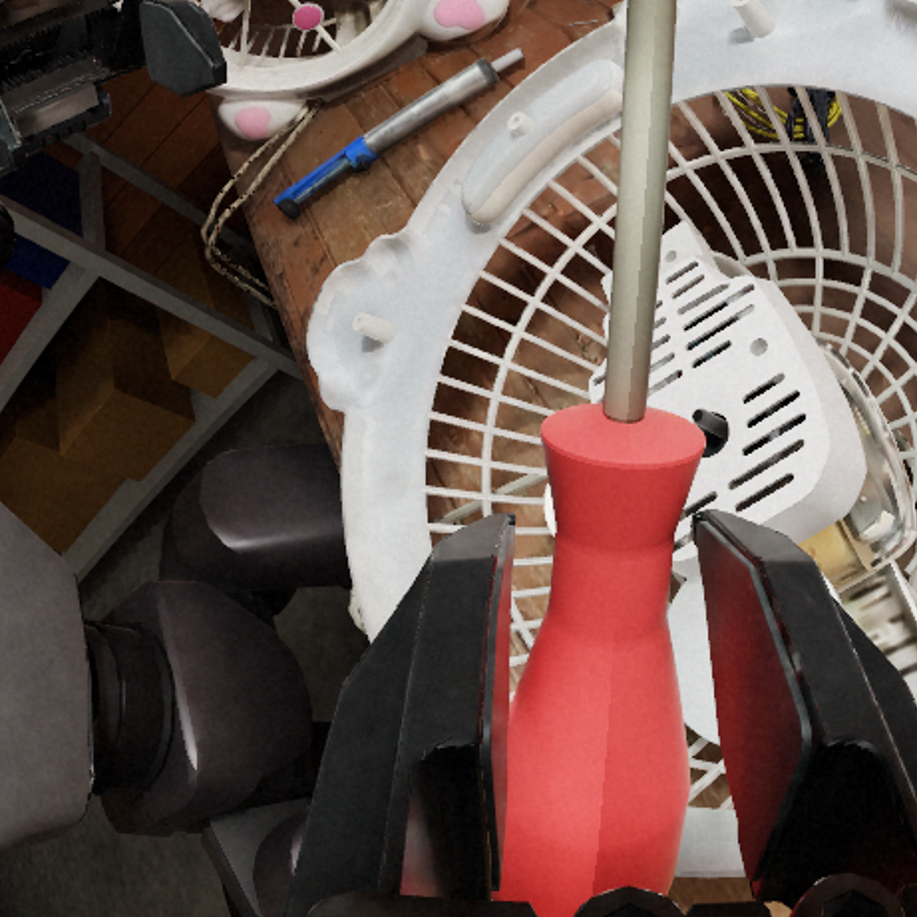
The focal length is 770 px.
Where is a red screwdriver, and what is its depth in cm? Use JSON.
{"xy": [609, 536], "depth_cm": 8.7}
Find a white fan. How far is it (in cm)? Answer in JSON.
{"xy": [378, 38], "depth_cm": 41.6}
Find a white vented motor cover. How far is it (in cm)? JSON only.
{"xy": [824, 460], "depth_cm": 19.2}
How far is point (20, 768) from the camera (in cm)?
23.8
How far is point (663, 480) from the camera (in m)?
0.083
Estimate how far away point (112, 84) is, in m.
1.123
